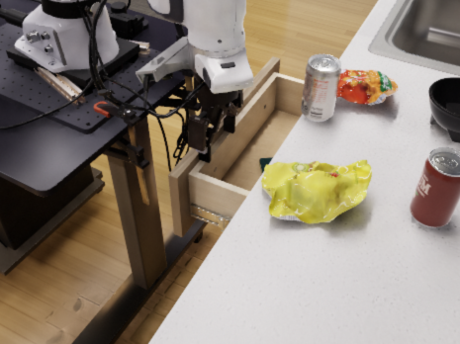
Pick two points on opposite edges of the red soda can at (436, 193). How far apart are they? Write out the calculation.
Real size ≈ 11.2 cm
Edges: (422, 225), (456, 150)
Apparent size = √((456 - 422)² + (225 - 150)²) = 82 px
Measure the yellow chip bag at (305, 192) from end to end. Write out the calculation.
Real size ≈ 13.7 cm
Edges: (267, 193), (366, 191)
Apparent size = √((366 - 267)² + (193 - 191)²) = 99 px
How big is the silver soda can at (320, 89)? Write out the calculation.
Real size ≈ 11.3 cm
Edges: (317, 121), (325, 54)
Apparent size = √((325 - 317)² + (121 - 54)²) = 67 px
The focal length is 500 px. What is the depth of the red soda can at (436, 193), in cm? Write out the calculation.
Distance = focal length × real size / apparent size = 500 × 11.2 / 82 = 68.3 cm
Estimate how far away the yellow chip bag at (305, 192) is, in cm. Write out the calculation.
Distance = focal length × real size / apparent size = 500 × 13.7 / 99 = 69.2 cm
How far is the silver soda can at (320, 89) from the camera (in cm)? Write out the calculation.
Distance = focal length × real size / apparent size = 500 × 11.3 / 67 = 84.3 cm
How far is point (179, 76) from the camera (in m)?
1.098
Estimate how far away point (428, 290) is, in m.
0.616
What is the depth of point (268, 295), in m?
0.603
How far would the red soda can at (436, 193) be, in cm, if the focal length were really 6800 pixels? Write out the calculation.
Distance = focal length × real size / apparent size = 6800 × 11.2 / 82 = 928.8 cm
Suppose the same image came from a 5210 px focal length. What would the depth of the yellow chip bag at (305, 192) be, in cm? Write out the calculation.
Distance = focal length × real size / apparent size = 5210 × 13.7 / 99 = 721.0 cm
